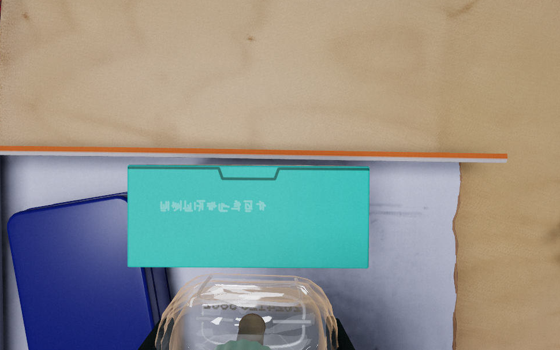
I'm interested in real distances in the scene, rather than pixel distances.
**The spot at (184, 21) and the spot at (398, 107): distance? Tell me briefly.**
About 11.0 centimetres apart.

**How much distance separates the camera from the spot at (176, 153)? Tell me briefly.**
16.9 centimetres or so.

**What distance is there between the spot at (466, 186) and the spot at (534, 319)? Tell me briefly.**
That's roughly 7.2 centimetres.

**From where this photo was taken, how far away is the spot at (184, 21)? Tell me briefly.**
Estimated at 21.5 centimetres.

